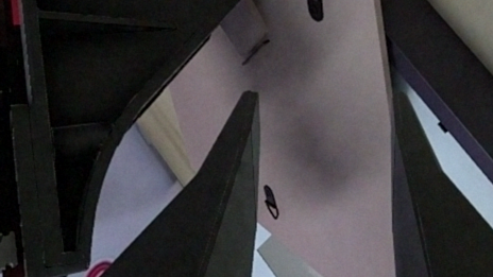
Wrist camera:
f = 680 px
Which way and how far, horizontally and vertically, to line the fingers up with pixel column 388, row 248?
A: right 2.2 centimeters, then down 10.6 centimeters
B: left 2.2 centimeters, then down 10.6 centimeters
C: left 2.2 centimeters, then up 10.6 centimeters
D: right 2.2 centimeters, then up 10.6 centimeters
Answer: A
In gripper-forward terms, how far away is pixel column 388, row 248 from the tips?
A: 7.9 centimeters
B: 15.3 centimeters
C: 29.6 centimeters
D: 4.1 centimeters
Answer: A
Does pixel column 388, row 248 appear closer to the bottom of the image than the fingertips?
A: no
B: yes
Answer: B
